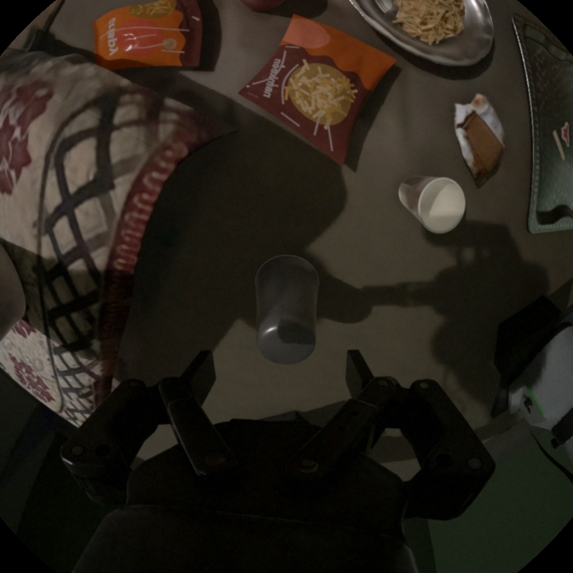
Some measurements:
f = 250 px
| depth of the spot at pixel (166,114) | 11.2 cm |
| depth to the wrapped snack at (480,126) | 17.0 cm |
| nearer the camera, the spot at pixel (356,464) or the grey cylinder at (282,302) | the spot at pixel (356,464) |
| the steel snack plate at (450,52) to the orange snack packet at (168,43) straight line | 27.9 cm |
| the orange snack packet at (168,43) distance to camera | 13.9 cm |
